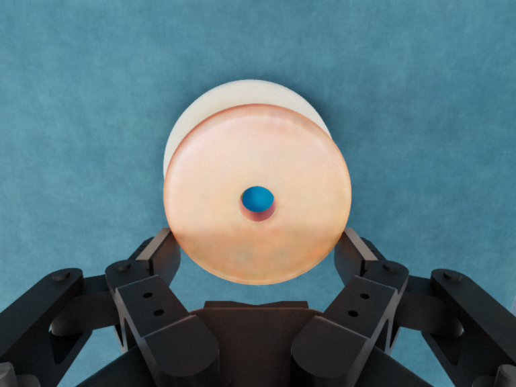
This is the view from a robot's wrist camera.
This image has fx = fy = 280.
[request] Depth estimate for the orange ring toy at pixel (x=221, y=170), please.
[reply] About 12.6 cm.
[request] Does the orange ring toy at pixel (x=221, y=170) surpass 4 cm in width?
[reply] Yes.
